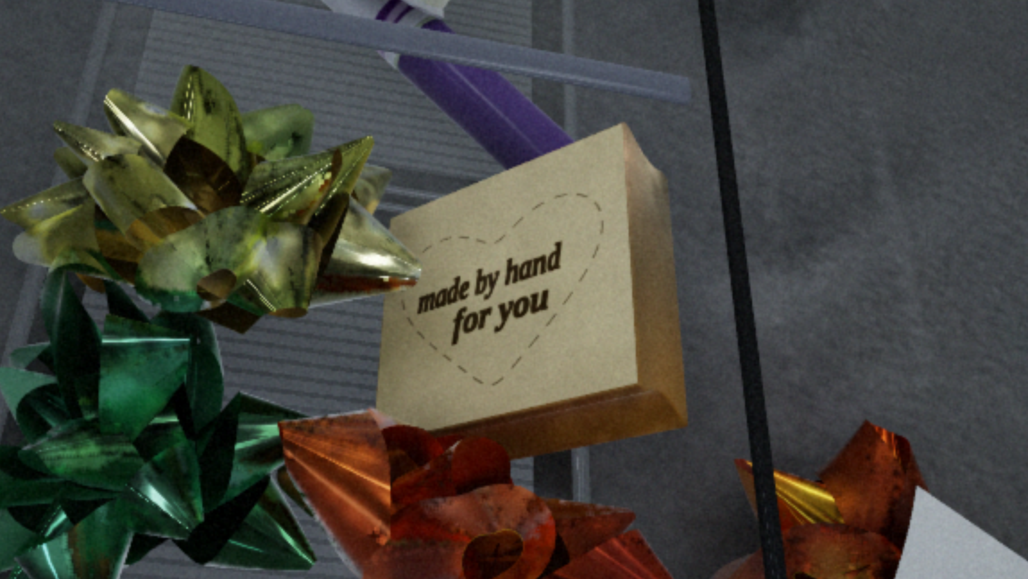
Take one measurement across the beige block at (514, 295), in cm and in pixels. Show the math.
Actual size ≈ 5.4 cm
Edges: (383, 307), (676, 281)
Apparent size = sqrt((676 - 383)^2 + (307 - 281)^2) = 294 px
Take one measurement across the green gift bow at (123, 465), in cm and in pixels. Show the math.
Actual size ≈ 5.5 cm
Edges: (5, 402), (312, 566)
Apparent size = sqrt((312 - 5)^2 + (566 - 402)^2) = 348 px
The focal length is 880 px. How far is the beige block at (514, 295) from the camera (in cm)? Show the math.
Distance from the camera = focal length * actual size / apparent size = 880 * 5.4 / 294 = 16.2 cm
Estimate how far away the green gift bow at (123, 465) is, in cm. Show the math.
Distance from the camera = focal length * actual size / apparent size = 880 * 5.5 / 348 = 13.9 cm
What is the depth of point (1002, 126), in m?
0.247
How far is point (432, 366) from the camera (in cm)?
15.5
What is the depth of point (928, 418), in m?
0.201
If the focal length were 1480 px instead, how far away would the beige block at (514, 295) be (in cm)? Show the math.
Distance from the camera = focal length * actual size / apparent size = 1480 * 5.4 / 294 = 27.2 cm
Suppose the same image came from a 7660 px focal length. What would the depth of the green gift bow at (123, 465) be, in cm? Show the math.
Distance from the camera = focal length * actual size / apparent size = 7660 * 5.5 / 348 = 121.1 cm
